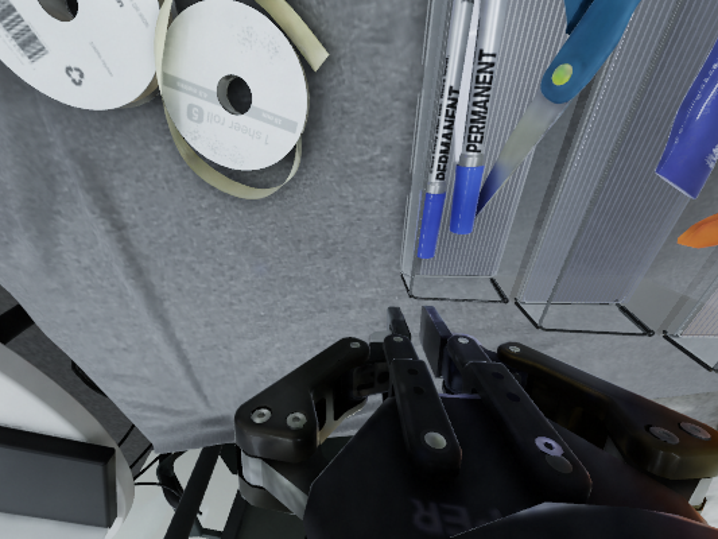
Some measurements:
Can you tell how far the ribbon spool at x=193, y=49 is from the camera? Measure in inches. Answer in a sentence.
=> From the lens, the ribbon spool at x=193, y=49 is about 6.0 inches away.
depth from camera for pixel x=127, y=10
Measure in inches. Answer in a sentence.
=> The scene depth at pixel x=127, y=10 is 5.6 inches.
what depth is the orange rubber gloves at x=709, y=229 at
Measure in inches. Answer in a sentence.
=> In camera coordinates, the orange rubber gloves at x=709, y=229 have a depth of 5.9 inches.
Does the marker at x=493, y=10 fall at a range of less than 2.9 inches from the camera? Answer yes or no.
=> no
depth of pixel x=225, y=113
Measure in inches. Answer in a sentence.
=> The estimated depth of pixel x=225, y=113 from the camera is 6.6 inches.
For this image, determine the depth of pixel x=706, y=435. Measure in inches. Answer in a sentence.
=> The camera is separated from pixel x=706, y=435 by 3.1 inches.
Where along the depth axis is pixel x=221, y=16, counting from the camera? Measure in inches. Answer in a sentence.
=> As far as I can tell, pixel x=221, y=16 is 5.8 inches from the camera.
